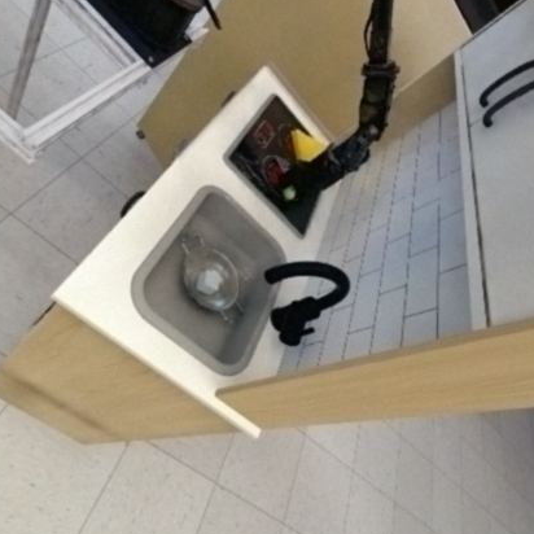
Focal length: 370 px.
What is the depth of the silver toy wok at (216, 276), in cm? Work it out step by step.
Physical span ≈ 8.4 cm
Endpoints: (184, 279), (238, 275)
Apparent span = √((238 - 184)² + (279 - 275)²) = 54 px
Depth = focal length × physical span / apparent span = 370 × 8.4 / 54 = 57.6 cm
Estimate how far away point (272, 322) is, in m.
0.52
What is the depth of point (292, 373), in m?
0.34
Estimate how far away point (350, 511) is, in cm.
143.8
